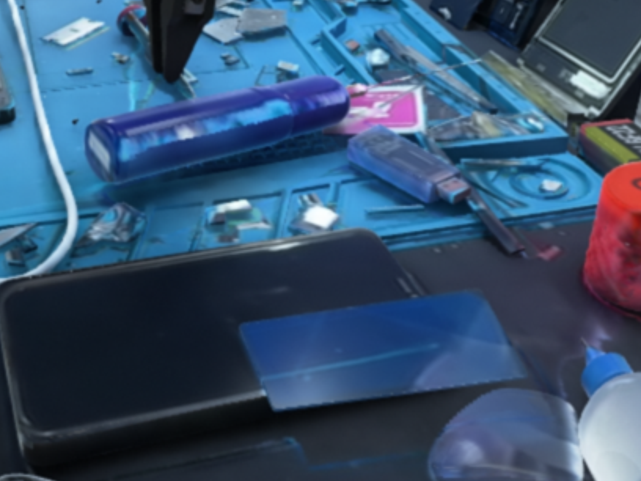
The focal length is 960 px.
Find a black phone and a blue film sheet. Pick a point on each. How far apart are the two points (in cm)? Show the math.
Black phone: pixel (167, 323), depth ≈ 33.5 cm
Blue film sheet: pixel (333, 368), depth ≈ 31.0 cm
Difference across the image ≈ 5.5 cm
Depth difference = 33.5 - 31.0 = 2.5 cm
Distance = √(difference across the image² + depth difference²) = √(5.5² + 2.5²) = 6.0 cm
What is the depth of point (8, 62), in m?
0.556
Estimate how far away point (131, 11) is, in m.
0.573
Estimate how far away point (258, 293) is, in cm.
34.9
